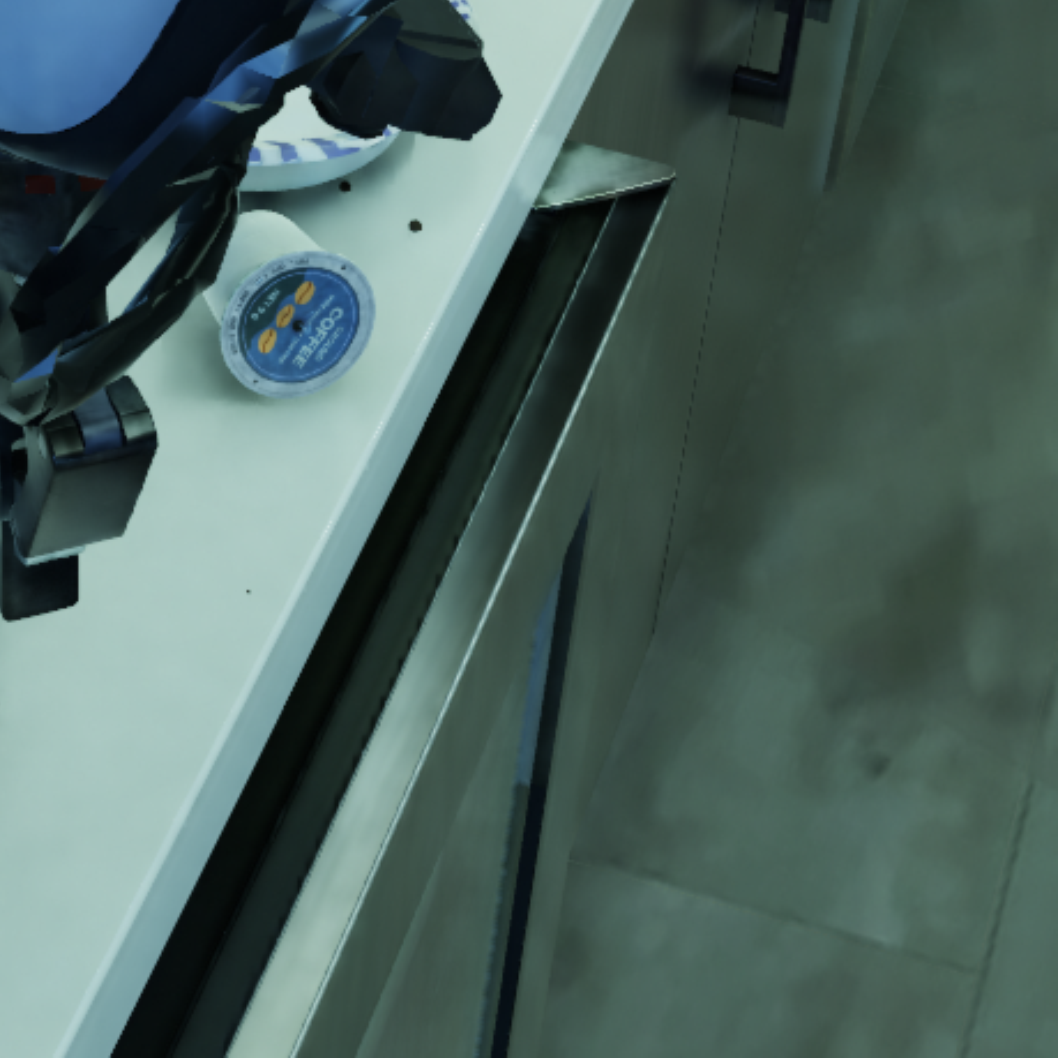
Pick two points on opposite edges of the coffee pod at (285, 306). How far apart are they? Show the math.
Physical size ≈ 4.9 cm
Opposite edges: (237, 379), (324, 248)
Size in the image = √((324 − 237)² + (379 − 248)²) = 157 px
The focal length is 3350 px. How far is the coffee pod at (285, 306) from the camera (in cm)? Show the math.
Depth = focal length × physical size ÷ size in the image = 3350 × 4.9 ÷ 157 = 104.6 cm
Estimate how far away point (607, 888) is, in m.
2.037
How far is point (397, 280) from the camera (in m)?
1.087
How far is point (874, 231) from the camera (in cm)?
256.4
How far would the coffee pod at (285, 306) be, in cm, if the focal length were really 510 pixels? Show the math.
Depth = focal length × physical size ÷ size in the image = 510 × 4.9 ÷ 157 = 15.9 cm
